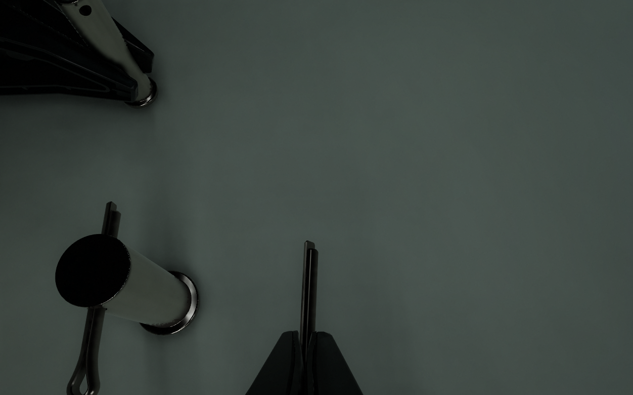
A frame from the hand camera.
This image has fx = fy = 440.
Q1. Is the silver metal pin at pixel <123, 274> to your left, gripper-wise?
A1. yep

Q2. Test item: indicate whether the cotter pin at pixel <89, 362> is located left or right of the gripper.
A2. left

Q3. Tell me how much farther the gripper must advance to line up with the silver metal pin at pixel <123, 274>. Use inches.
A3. 1.0 inches

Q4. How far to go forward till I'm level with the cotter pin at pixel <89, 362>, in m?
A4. 0.013 metres

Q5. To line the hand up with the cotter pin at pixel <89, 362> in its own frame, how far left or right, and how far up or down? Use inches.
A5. 2.2 inches to the left, 0.5 inches down

